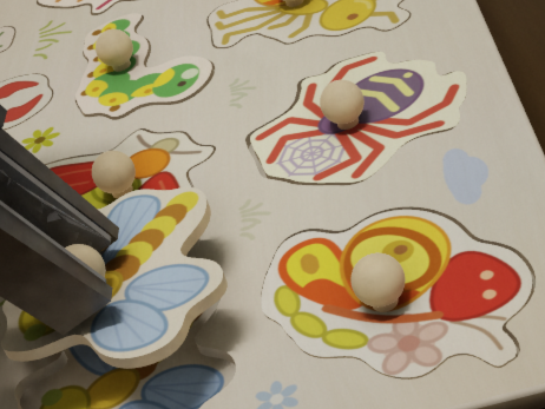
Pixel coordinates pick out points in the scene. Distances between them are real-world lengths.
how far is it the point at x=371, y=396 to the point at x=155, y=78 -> roughly 16.7 centimetres
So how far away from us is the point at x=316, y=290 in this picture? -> roughly 28.2 centimetres
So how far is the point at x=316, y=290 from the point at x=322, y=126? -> roughly 6.9 centimetres
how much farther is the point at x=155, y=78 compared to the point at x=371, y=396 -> roughly 13.1 centimetres
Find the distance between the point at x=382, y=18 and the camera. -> roughly 37.2 centimetres
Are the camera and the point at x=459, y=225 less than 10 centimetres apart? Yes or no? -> no
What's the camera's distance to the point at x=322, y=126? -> roughly 33.6 centimetres
